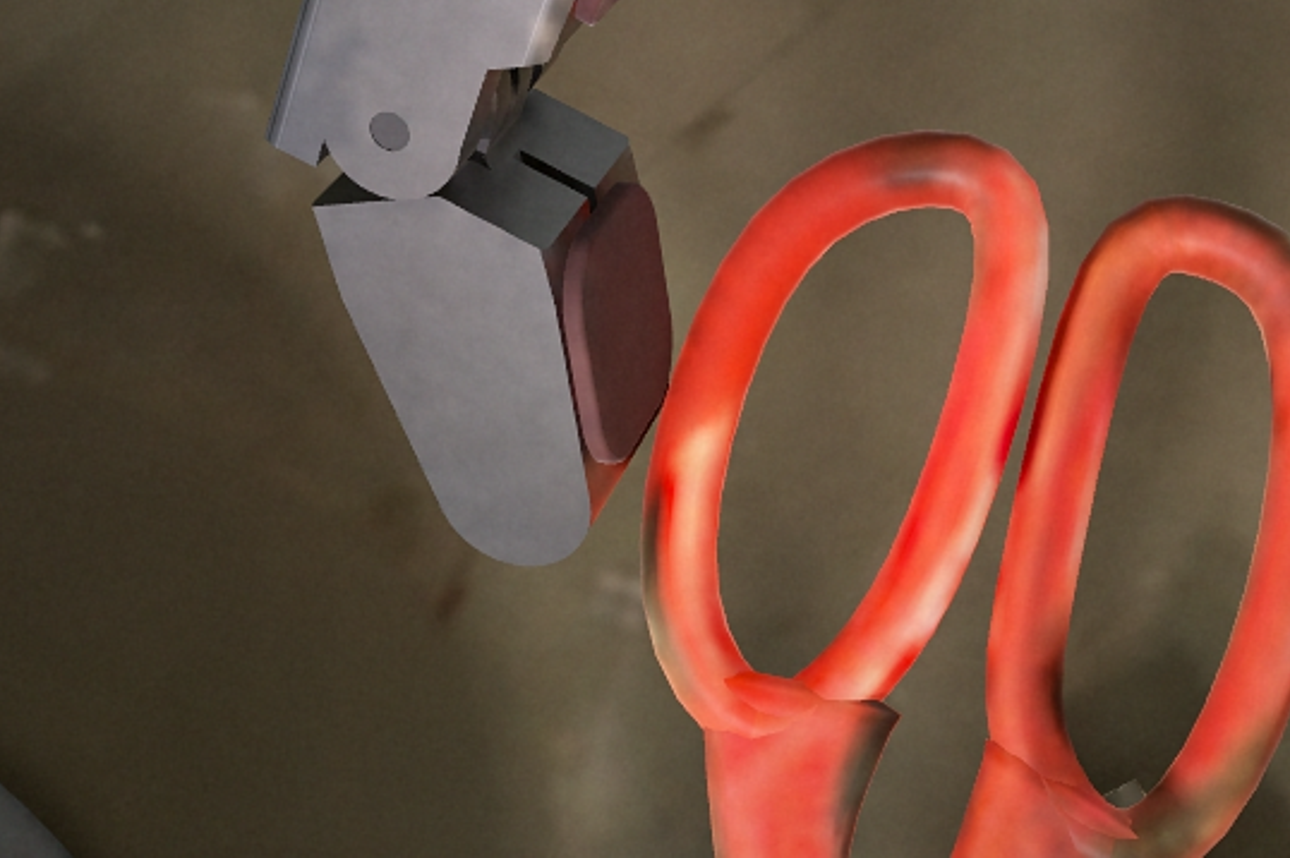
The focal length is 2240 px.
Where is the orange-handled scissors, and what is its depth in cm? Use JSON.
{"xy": [809, 741], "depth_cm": 29.0}
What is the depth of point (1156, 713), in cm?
44.5
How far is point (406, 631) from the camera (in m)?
0.466
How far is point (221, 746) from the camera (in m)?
0.461
